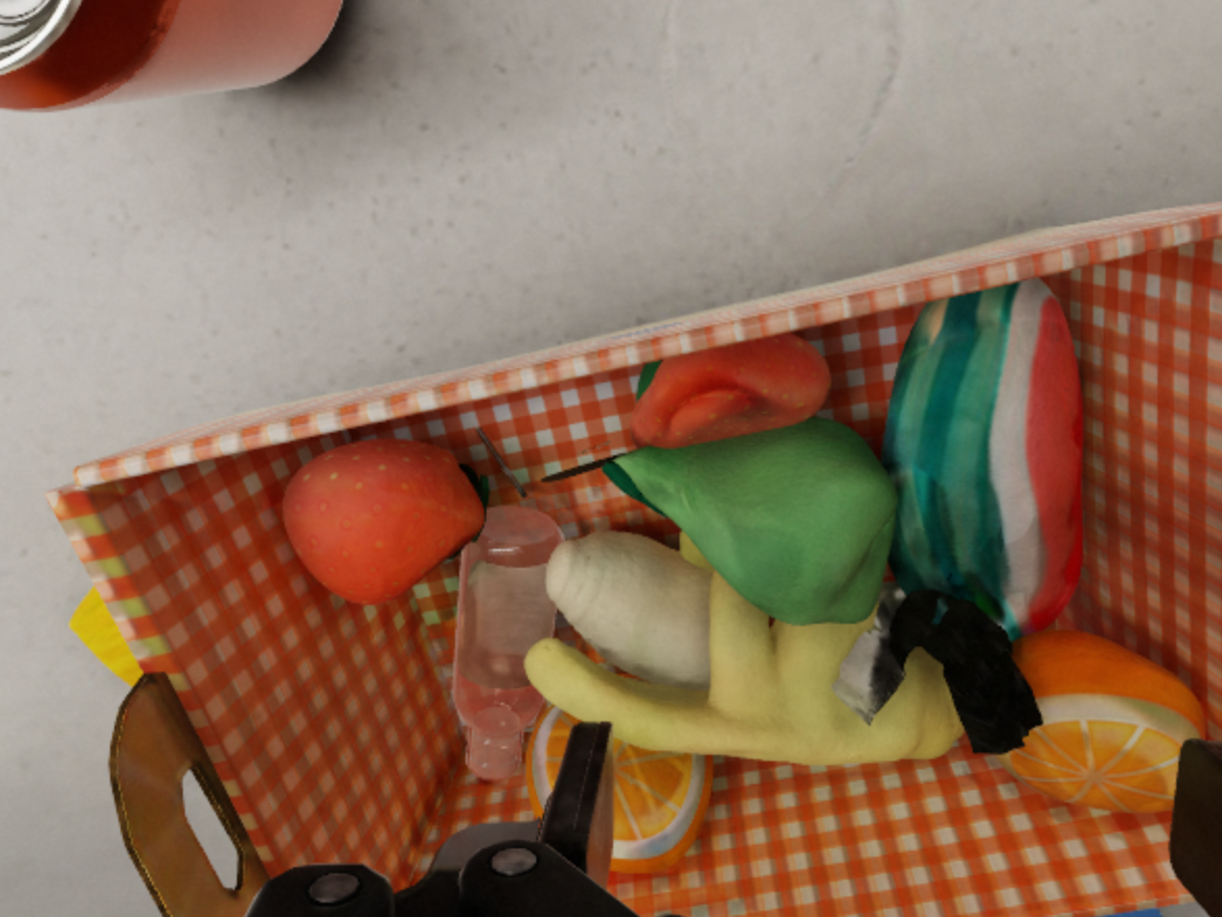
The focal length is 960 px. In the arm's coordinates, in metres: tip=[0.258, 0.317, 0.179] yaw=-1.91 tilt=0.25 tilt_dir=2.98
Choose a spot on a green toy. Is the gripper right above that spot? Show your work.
Green toy: at (792, 518)
Spot straight below the gripper: (801, 526)
Gap right in the picture ≈ -0.002 m
Gap up in the picture ≈ 0.002 m
Picture right, in the arm's axes = (cos(yaw), sin(yaw)) = (cos(-1.91), sin(-1.91)) = (-0.333, -0.943)
Picture up, in the arm's axes = (-sin(yaw), cos(yaw)) = (0.943, -0.333)
Move = gap right × picture right + gap up × picture up = -0.002 × (-0.333, -0.943) + 0.002 × (0.943, -0.333) = (0.003, 0.001) m
Target = tip + move = (0.258, 0.317) + (0.003, 0.001) = (0.261, 0.318) m
Distance to move = √(0.003² + 0.001²) = 0.003 m
Lined up (within 0.02 m)? 0.003 < 0.02, so yes
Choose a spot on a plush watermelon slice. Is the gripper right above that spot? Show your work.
Plush watermelon slice: at (990, 454)
Spot straight below the gripper: (801, 526)
Gap right in the picture ≈ 0.046 m
Gap up in the picture ≈ 0.018 m
Picture right, in the arm's axes = (cos(yaw), sin(yaw)) = (cos(-1.91), sin(-1.91)) = (-0.333, -0.943)
Picture up, in the arm's axes = (-sin(yaw), cos(yaw)) = (0.943, -0.333)
Move = gap right × picture right + gap up × picture up = 0.046 × (-0.333, -0.943) + 0.018 × (0.943, -0.333) = (0.002, -0.049) m
Target = tip + move = (0.258, 0.317) + (0.002, -0.049) = (0.260, 0.268) m
Distance to move = √(0.002² + (-0.049)²) = 0.049 m
Lined up (within 0.02 m)? 0.049 ≥ 0.02, so no
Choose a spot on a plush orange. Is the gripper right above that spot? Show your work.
Plush orange: at (1098, 703)
Spot straight below the gripper: (801, 526)
Gap right in the picture ≈ 0.075 m
Gap up in the picture ≈ -0.041 m
Picture right, in the arm's axes = (cos(yaw), sin(yaw)) = (cos(-1.91), sin(-1.91)) = (-0.333, -0.943)
Picture up, in the arm's axes = (-sin(yaw), cos(yaw)) = (0.943, -0.333)
Move = gap right × picture right + gap up × picture up = 0.075 × (-0.333, -0.943) + (-0.041) × (0.943, -0.333) = (-0.064, -0.057) m
Target = tip + move = (0.258, 0.317) + (-0.064, -0.057) = (0.194, 0.260) m
Distance to move = √((-0.064)² + (-0.057)²) = 0.086 m
Lined up (within 0.02 m)? 0.086 ≥ 0.02, so no
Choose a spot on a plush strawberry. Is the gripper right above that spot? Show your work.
Plush strawberry: at (429, 508)
Spot straight below the gripper: (801, 526)
Gap right in the picture ≈ -0.096 m
Gap up in the picture ≈ -0.002 m
Picture right, in the arm's axes = (cos(yaw), sin(yaw)) = (cos(-1.91), sin(-1.91)) = (-0.333, -0.943)
Picture up, in the arm's axes = (-sin(yaw), cos(yaw)) = (0.943, -0.333)
Move = gap right × picture right + gap up × picture up = -0.096 × (-0.333, -0.943) + (-0.002) × (0.943, -0.333) = (0.030, 0.091) m
Target = tip + move = (0.258, 0.317) + (0.030, 0.091) = (0.288, 0.408) m
Distance to move = √(0.030² + 0.091²) = 0.096 m
Lined up (within 0.02 m)? 0.096 ≥ 0.02, so no
